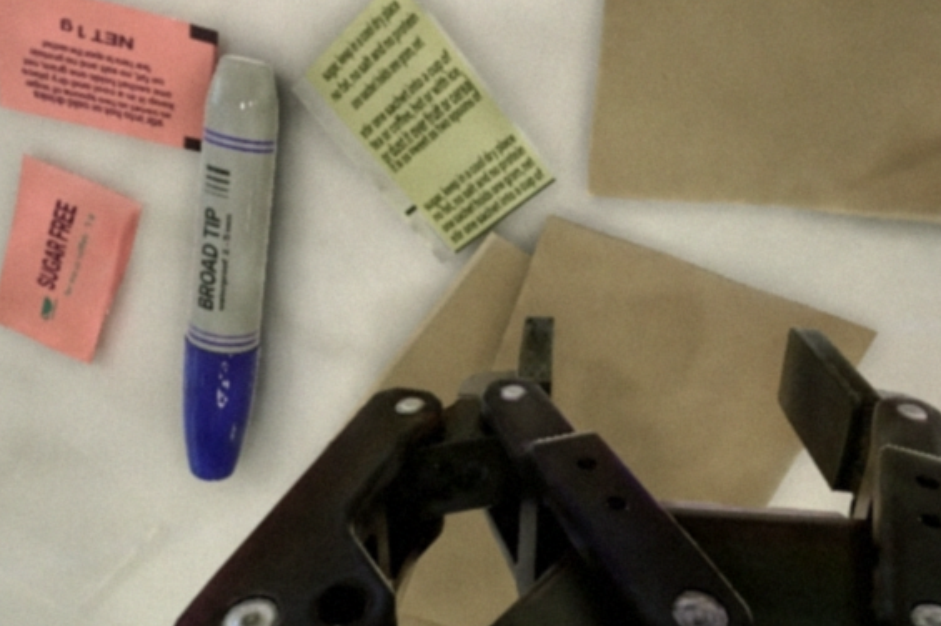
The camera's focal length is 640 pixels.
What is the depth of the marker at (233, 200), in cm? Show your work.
Physical size ≈ 8.6 cm
Edges: (220, 352), (246, 58)
Size in the image = √((246 − 220)² + (352 − 58)²) = 295 px
Depth = focal length × physical size / size in the image = 640 × 8.6 / 295 = 18.7 cm
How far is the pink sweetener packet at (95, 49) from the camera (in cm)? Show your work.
Physical size ≈ 3.7 cm
Edges: (79, 124), (107, 1)
Size in the image = √((107 − 79)² + (124 − 1)²) = 126 px
Depth = focal length × physical size / size in the image = 640 × 3.7 / 126 = 18.8 cm
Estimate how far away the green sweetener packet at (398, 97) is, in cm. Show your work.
Physical size ≈ 6.8 cm
Edges: (344, 29), (498, 223)
Size in the image = √((498 − 344)² + (223 − 29)²) = 248 px
Depth = focal length × physical size / size in the image = 640 × 6.8 / 248 = 17.5 cm
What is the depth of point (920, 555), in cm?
7.7
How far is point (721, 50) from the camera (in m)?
0.17
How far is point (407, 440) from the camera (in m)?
0.10
